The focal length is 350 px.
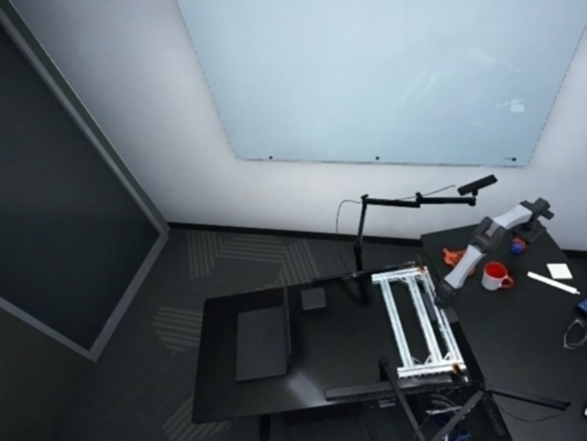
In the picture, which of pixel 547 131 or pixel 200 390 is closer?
pixel 200 390

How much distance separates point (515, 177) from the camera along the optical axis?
2.12 metres

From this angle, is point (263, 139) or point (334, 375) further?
point (263, 139)

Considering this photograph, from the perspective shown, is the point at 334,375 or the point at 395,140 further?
the point at 395,140

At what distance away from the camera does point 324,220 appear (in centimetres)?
287.1

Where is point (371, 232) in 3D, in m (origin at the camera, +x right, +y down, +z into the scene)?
(0.626, 0.100, 2.841)

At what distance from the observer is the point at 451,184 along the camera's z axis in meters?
2.27

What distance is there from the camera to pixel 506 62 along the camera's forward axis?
1.62 metres

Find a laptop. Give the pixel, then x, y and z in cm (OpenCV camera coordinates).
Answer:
[266,361], at (-12.5, 64.9, 162.1)

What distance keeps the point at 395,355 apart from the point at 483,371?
0.34 meters

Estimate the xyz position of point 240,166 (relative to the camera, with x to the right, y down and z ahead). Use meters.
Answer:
(-0.394, -0.401, 2.627)

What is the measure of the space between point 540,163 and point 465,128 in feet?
1.66

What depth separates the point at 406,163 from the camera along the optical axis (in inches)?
87.79

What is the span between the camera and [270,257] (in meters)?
3.06

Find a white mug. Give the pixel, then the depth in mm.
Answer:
(494, 280), 1555 mm

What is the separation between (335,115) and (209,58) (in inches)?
30.68

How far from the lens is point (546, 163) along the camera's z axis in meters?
1.99

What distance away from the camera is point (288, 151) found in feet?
7.73

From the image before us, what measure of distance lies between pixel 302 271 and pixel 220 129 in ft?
4.23
